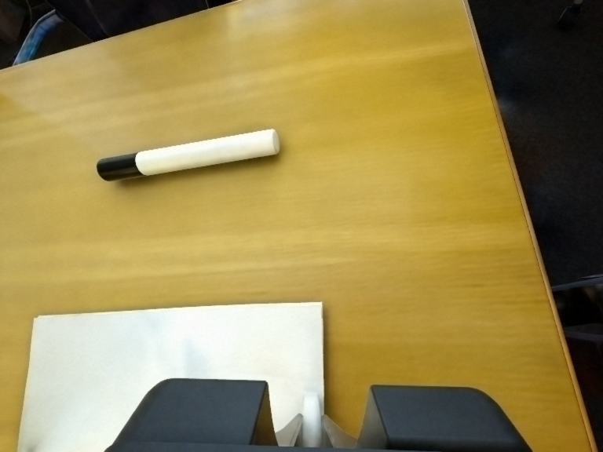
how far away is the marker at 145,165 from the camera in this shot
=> Roughly 20.4 centimetres.
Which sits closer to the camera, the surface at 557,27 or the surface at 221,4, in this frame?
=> Pretty sure it's the surface at 221,4.
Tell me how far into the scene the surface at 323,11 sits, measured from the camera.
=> The camera is 22.7 centimetres from the surface at 323,11.
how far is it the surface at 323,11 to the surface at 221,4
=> Best guess: 11.2 centimetres.
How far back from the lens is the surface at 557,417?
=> 12.6 centimetres, roughly.
